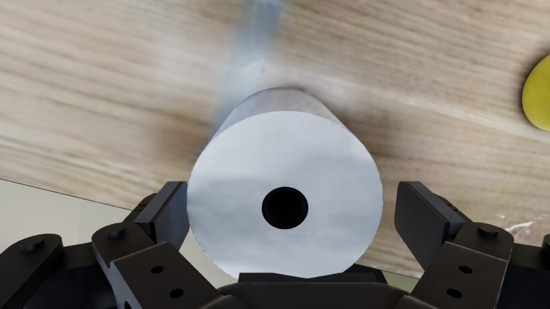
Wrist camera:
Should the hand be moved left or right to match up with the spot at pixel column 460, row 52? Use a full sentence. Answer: With respect to the fingers, the spot at pixel column 460, row 52 is located on the right.
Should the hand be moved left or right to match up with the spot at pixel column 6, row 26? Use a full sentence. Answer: With respect to the fingers, the spot at pixel column 6, row 26 is located on the left.
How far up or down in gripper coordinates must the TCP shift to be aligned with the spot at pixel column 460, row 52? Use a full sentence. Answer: The TCP, moving up or down in the end effector's frame to center on the spot at pixel column 460, row 52, needs to go 2.3 inches up.
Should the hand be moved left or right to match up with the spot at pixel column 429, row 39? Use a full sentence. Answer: With respect to the fingers, the spot at pixel column 429, row 39 is located on the right.
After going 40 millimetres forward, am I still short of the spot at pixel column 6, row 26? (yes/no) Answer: yes
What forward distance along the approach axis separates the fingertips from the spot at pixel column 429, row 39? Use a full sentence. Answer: The gripper's remaining advance to be level with the spot at pixel column 429, row 39 is 2.2 inches.
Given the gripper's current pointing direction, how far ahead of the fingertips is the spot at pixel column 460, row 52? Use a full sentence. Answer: To be level with the spot at pixel column 460, row 52, the gripper must still advance 2.2 inches.
